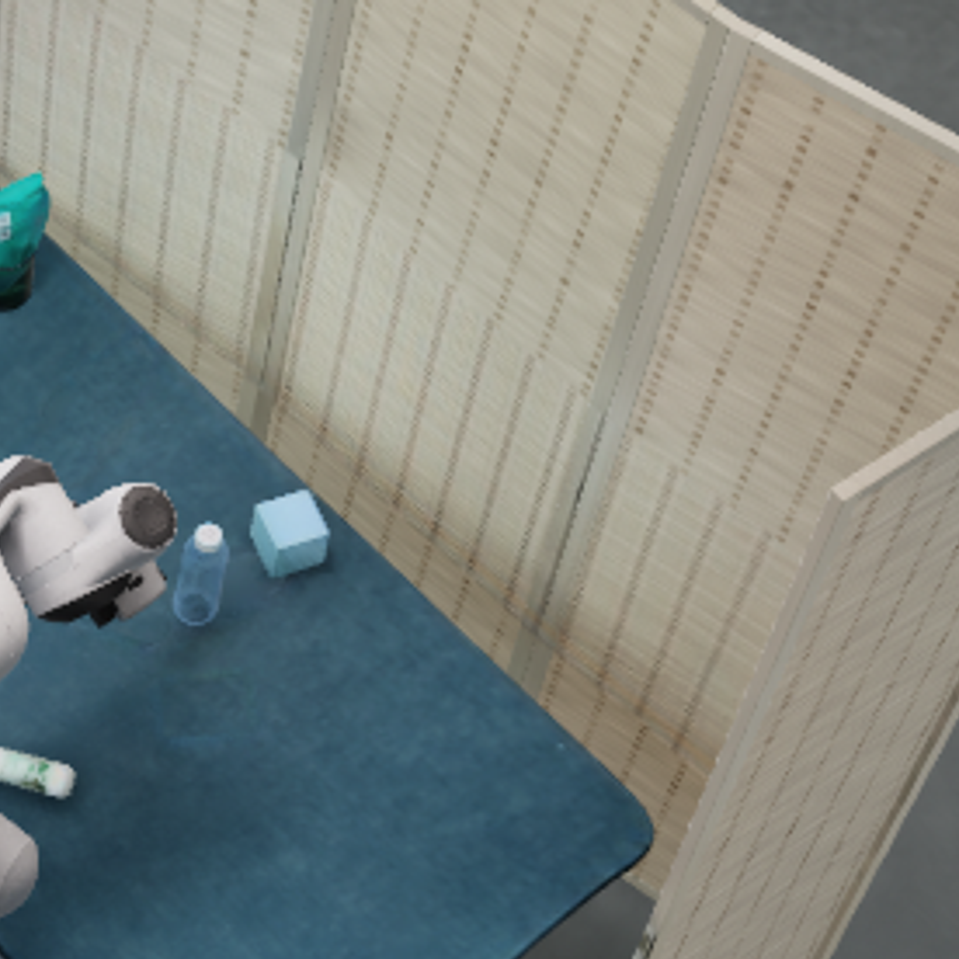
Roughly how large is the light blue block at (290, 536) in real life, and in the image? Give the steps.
Physical span ≈ 9.2 cm
Edges: (272, 500), (305, 565)
Apparent span = √((305 − 272)² + (565 − 500)²) = 73 px
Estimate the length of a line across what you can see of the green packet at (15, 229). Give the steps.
Physical span ≈ 10.6 cm
Edges: (10, 184), (19, 263)
Apparent span = √((19 − 10)² + (263 − 184)²) = 80 px
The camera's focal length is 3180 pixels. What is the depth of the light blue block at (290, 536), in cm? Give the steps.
Distance from the camera = focal length × physical span ÷ apparent span = 3180 × 9.2 ÷ 73 = 400.8 cm
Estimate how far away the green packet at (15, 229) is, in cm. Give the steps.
Distance from the camera = focal length × physical span ÷ apparent span = 3180 × 10.6 ÷ 80 = 421.4 cm
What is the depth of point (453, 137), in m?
3.68
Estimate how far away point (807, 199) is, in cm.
333.7
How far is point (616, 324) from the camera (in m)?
3.68
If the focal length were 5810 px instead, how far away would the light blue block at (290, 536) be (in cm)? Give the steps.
Distance from the camera = focal length × physical span ÷ apparent span = 5810 × 9.2 ÷ 73 = 732.2 cm
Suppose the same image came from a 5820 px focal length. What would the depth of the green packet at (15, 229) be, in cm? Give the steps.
Distance from the camera = focal length × physical span ÷ apparent span = 5820 × 10.6 ÷ 80 = 771.1 cm
